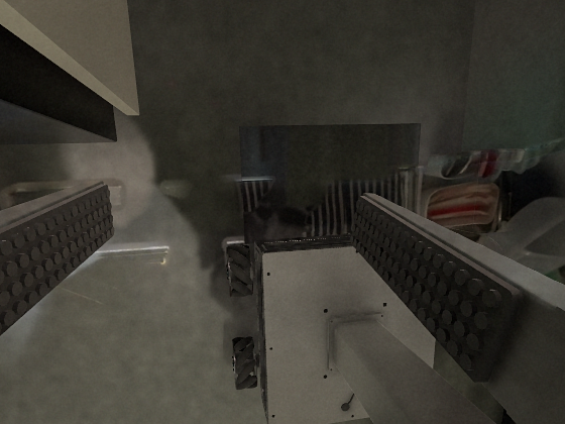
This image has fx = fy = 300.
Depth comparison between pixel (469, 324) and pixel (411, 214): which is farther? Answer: Pixel (411, 214).
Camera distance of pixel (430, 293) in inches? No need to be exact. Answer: 3 in.
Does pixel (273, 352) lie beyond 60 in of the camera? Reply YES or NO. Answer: NO.
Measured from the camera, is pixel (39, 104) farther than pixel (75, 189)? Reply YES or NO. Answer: YES.
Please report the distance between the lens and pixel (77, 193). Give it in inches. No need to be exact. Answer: 4 in.
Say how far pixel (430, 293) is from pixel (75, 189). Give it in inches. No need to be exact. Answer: 4 in.
